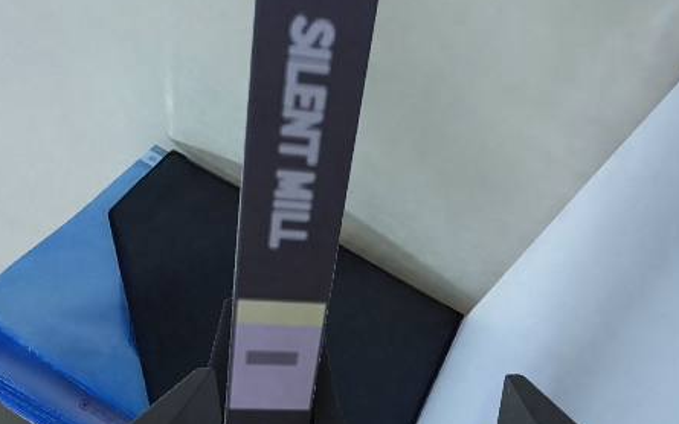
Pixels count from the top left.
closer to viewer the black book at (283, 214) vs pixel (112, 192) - the black book at (283, 214)
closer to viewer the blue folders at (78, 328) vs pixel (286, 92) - pixel (286, 92)
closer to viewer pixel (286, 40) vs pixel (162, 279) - pixel (286, 40)
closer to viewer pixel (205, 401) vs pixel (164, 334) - pixel (205, 401)
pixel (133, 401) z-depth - 46.4 centimeters
